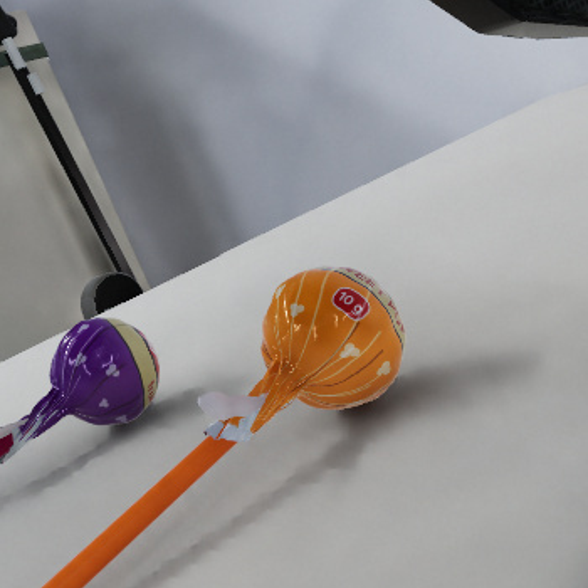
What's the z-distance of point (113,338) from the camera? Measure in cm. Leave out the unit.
20.5

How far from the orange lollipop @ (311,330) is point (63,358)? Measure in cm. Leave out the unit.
8.3

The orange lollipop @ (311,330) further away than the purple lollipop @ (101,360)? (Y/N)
N

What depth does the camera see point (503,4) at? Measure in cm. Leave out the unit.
10.3

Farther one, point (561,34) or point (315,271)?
point (315,271)

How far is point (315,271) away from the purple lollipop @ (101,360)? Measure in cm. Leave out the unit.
7.2

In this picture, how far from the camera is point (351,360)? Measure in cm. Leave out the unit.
14.4

